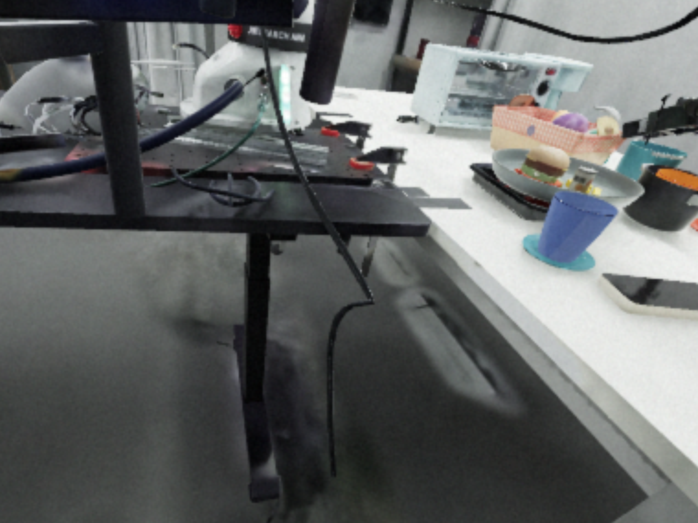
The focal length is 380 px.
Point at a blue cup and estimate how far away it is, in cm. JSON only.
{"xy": [564, 235], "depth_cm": 51.5}
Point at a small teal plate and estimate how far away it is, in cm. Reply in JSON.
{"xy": [577, 265], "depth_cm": 54.1}
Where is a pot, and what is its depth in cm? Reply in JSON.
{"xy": [664, 208], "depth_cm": 66.2}
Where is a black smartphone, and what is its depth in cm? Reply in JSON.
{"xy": [664, 301], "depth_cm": 46.3}
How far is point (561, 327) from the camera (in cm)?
42.5
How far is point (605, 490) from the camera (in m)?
1.105
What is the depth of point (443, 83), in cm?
101.7
